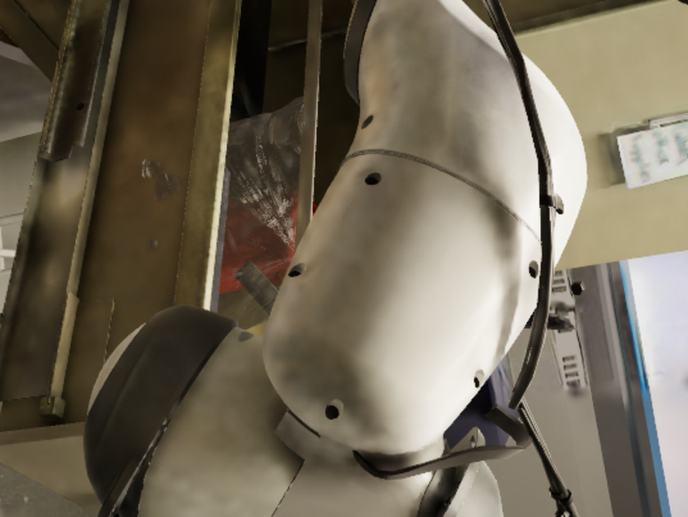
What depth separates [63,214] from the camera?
87.2 centimetres

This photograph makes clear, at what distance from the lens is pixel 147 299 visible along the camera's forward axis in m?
0.79

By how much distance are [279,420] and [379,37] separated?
187 mm

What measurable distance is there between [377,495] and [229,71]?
0.50m

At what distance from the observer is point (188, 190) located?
2.710 ft

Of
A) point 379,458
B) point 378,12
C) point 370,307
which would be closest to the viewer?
point 370,307

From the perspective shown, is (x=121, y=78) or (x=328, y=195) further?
(x=121, y=78)

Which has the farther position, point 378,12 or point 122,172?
point 122,172

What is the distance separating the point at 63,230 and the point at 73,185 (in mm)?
45

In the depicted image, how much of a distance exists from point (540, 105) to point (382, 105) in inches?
2.75

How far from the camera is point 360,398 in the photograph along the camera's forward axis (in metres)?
0.42

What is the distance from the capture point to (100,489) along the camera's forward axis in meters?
0.50

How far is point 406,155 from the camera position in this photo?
447 mm

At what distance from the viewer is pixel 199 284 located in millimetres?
774

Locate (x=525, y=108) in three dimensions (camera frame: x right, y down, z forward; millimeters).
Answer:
(76, -63, 439)

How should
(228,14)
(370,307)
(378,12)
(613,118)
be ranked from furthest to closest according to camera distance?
(228,14)
(613,118)
(378,12)
(370,307)

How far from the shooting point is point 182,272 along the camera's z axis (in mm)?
786

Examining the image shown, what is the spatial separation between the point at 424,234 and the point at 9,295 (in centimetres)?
50.7

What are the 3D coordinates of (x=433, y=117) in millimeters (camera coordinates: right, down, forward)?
(39, -61, 454)

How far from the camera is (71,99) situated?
0.92 metres

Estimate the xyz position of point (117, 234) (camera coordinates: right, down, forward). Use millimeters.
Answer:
(-184, -20, 839)

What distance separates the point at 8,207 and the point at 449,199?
2.07 metres

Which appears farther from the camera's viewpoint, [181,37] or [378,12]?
[181,37]
